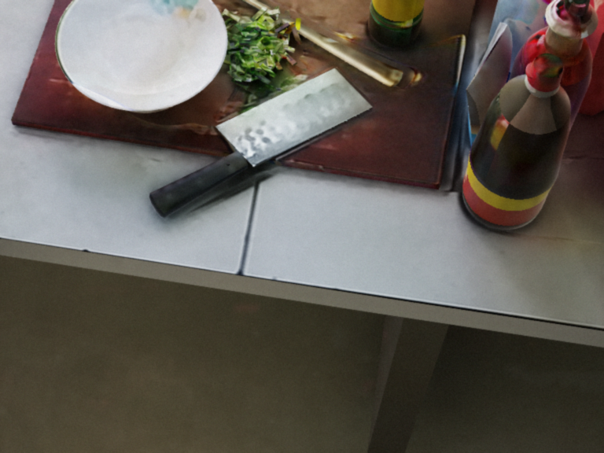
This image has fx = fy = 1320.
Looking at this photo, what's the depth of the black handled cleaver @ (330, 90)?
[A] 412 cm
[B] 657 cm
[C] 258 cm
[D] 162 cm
[D] 162 cm
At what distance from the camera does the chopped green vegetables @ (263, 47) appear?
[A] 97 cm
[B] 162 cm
[B] 162 cm
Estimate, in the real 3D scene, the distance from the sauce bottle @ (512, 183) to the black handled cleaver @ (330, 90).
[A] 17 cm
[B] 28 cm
[B] 28 cm
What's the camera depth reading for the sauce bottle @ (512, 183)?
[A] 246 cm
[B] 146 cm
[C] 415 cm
[B] 146 cm
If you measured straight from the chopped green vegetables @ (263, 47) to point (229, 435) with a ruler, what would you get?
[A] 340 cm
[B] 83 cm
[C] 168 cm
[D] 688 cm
[B] 83 cm
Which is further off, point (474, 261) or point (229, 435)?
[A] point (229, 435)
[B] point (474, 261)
[A] point (229, 435)
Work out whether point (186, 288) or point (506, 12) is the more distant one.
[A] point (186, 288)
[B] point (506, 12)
[A] point (186, 288)
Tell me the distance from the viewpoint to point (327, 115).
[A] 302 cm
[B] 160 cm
[B] 160 cm
